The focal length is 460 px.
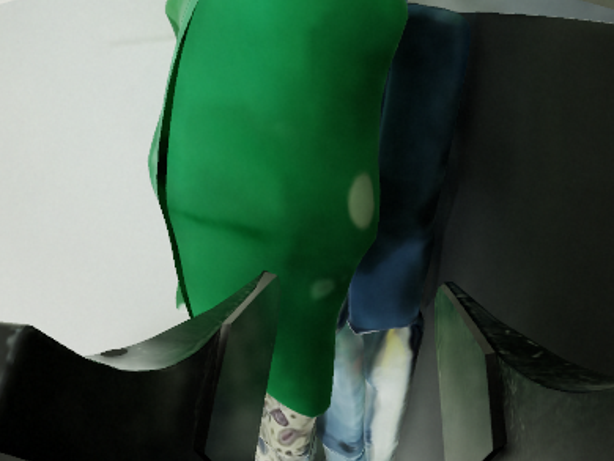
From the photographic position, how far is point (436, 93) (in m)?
0.192

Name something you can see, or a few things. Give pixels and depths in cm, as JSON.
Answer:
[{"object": "crumpled green cloth", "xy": [281, 175], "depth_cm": 14.6}]

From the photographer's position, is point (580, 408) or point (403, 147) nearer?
point (580, 408)

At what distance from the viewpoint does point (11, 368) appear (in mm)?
34

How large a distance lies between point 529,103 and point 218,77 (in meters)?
0.108

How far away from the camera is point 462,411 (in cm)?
10.0

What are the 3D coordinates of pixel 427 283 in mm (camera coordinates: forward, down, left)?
(272, 32, -73)

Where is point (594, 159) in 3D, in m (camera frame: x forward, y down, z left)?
(0.113, -0.022, -0.081)

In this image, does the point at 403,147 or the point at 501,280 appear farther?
the point at 403,147

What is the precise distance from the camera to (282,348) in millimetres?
165

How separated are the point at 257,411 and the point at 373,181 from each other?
84mm

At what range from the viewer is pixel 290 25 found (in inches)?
5.59

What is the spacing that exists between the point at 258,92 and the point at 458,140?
0.112 m

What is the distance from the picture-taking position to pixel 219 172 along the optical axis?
0.153m

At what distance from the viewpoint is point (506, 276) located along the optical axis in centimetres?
17.1

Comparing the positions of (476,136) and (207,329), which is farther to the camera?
(476,136)

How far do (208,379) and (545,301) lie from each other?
11.4cm

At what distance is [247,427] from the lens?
111mm
